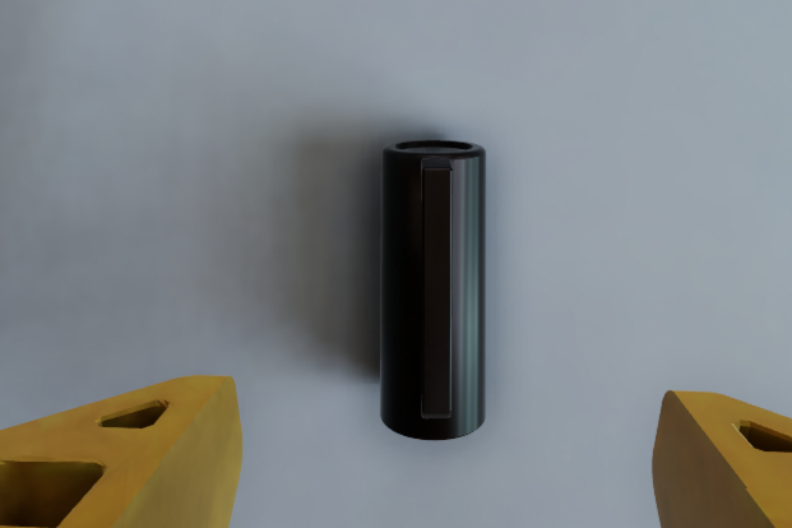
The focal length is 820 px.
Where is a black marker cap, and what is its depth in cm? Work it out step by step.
Location: (450, 324)
Edge pixels: (432, 140), (432, 440)
Apparent size = 440 - 140 = 300 px
True size ≈ 4.6 cm
Distance from the camera = focal length · true size / apparent size = 820 · 4.6 / 300 = 12.6 cm
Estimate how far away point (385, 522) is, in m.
0.147
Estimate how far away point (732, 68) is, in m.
0.131
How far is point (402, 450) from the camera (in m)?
0.145
